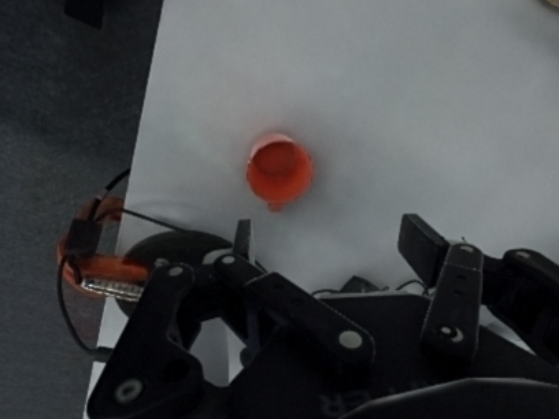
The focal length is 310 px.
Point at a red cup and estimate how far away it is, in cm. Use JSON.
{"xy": [291, 174], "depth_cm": 30.7}
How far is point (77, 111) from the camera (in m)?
0.897
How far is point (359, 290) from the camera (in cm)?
38.7
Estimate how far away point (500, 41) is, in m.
0.276
